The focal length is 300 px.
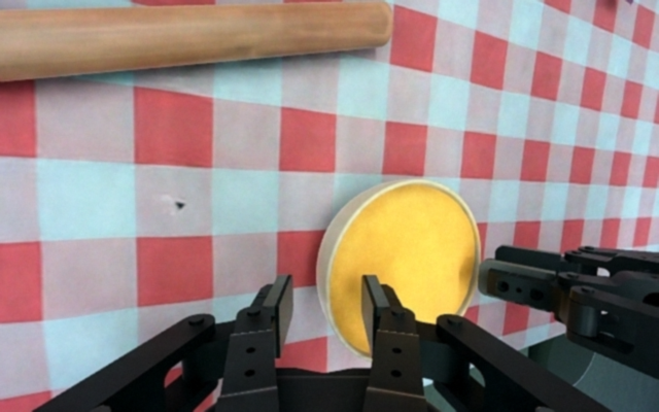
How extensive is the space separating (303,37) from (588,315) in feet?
0.64

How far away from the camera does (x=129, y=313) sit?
172 millimetres

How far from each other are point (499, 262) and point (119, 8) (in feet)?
0.77

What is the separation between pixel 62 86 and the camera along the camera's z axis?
149mm

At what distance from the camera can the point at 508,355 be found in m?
0.09

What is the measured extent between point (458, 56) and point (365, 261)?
0.19 meters

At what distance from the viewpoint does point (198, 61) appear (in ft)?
0.51

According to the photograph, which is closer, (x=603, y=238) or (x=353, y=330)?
(x=353, y=330)

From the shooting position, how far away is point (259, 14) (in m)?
0.16

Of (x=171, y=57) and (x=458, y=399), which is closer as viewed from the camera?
(x=458, y=399)

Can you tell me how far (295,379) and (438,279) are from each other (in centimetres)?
14.7

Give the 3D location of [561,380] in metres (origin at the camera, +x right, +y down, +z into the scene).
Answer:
(0.058, 0.044, 0.077)

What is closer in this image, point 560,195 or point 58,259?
point 58,259

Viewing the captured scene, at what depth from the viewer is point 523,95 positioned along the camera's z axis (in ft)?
0.93

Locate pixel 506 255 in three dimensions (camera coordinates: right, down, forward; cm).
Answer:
(12.4, 3.5, 21.5)

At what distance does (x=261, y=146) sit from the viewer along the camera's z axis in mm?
190

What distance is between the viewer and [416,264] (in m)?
0.20
